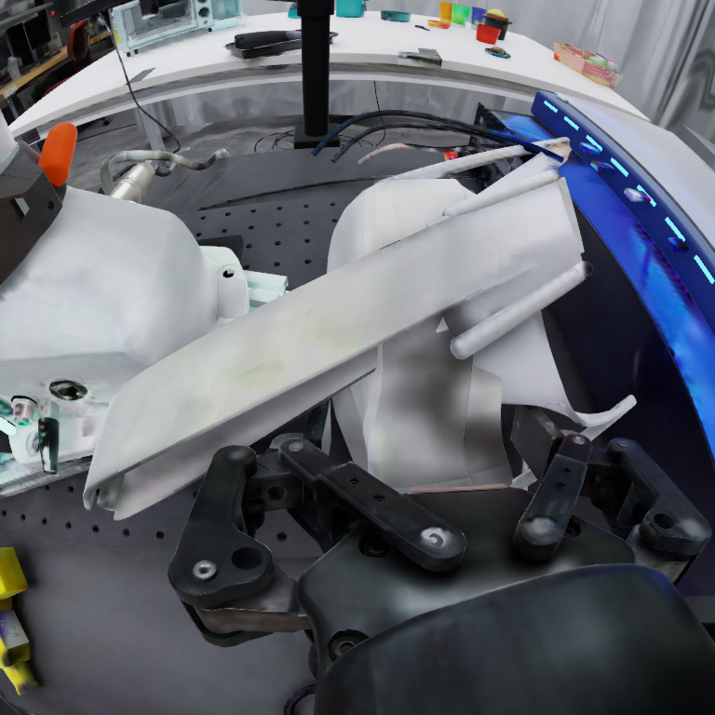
Would a move to the left bring the gripper in line with the laptop @ x=645, y=162? Answer: no
gripper cam: up or down to line up with the laptop @ x=645, y=162? Answer in a sentence. Answer: Go up to aim at the laptop @ x=645, y=162.
how far in front of the tool tip is the laptop @ x=645, y=162, along the approach
Tell me briefly. Answer: Around 11.9 centimetres forward.
Gripper needs to go left or right to reach the point at x=556, y=121? Tell me briefly. Answer: The point at x=556, y=121? right.
Relative to my gripper, is the point at x=605, y=186 on the left or the right? Tell me briefly. Answer: Right for the point at x=605, y=186.
tool tip to the point at x=665, y=241, distance please
Tell me briefly. Answer: 23.7 centimetres.
What is the depth gap between the gripper fingertips and the point at x=556, y=121, along the approach direction only? Tell me briefly. Answer: 19.0 centimetres more.
